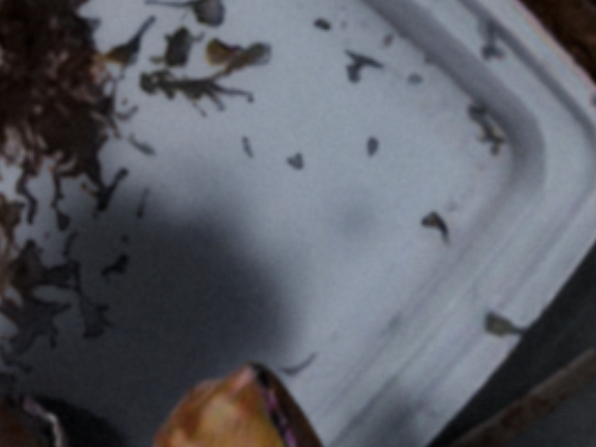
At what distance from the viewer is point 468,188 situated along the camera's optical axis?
0.638 ft

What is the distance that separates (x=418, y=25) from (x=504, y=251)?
3.06 inches

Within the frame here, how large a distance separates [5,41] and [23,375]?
0.123m

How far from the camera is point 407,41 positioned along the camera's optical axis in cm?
18.7

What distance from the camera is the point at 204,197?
7.35 inches

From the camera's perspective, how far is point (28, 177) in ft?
0.591

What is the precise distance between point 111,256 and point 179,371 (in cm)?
4.8

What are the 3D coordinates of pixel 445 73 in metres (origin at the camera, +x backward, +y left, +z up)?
(-0.190, -0.053, 0.053)

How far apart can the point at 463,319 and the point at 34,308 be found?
0.486 feet

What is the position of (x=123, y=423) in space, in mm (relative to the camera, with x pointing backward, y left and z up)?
(-191, 65, -74)

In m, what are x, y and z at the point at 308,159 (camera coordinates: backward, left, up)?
(-0.188, -0.003, 0.022)

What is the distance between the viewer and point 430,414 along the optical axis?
16.8 centimetres

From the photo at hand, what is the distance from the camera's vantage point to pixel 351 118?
0.188 metres

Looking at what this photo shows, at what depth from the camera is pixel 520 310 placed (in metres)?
0.168

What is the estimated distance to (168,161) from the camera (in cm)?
18.5

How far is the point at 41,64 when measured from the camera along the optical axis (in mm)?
171
